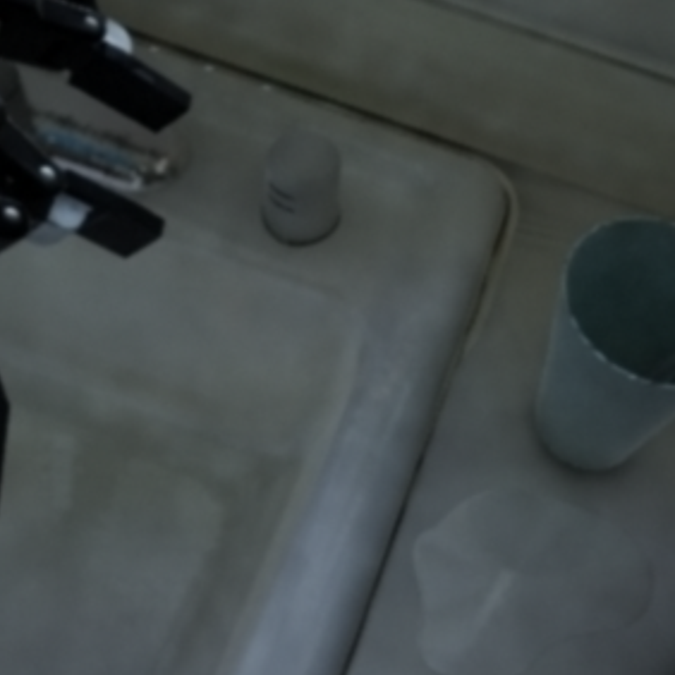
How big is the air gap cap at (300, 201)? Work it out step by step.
Real span ≈ 6.8 cm
Edge pixels: (299, 246), (303, 129)
Apparent span = √((303 - 299)² + (246 - 129)²) = 117 px
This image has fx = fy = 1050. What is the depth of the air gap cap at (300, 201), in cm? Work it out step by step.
Distance = focal length × real span / apparent span = 1050 × 6.8 / 117 = 61.0 cm
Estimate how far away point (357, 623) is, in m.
0.482
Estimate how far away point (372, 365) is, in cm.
55.4
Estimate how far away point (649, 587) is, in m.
0.519
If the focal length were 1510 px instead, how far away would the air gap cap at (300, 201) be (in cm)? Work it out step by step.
Distance = focal length × real span / apparent span = 1510 × 6.8 / 117 = 87.8 cm
